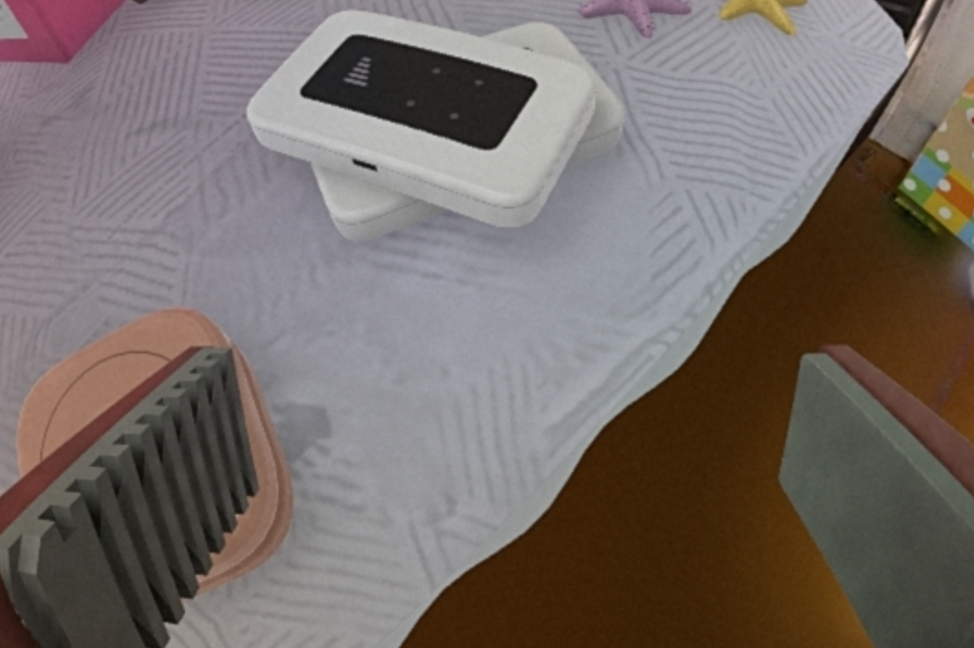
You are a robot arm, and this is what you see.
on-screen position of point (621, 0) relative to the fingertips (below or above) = above
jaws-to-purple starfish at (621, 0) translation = 3.9 centimeters right, 8.2 centimeters up, 19.0 centimeters forward
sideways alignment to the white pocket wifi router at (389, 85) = 3.8 centimeters left
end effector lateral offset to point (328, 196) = 5.4 centimeters left
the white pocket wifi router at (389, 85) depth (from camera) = 17.3 centimeters
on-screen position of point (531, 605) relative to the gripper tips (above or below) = below
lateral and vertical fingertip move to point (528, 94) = 0.2 centimeters right, 4.0 centimeters up
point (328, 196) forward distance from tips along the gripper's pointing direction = 11.1 centimeters
